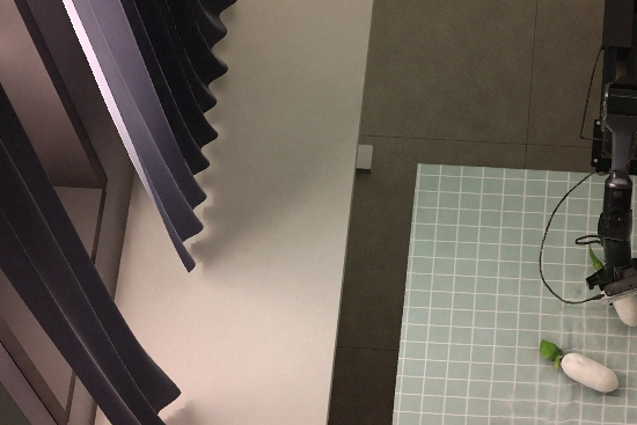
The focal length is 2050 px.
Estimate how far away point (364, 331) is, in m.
5.234
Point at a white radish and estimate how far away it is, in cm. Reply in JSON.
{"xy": [605, 381], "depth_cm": 429.3}
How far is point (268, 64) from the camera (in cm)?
474.7
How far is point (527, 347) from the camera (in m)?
4.386
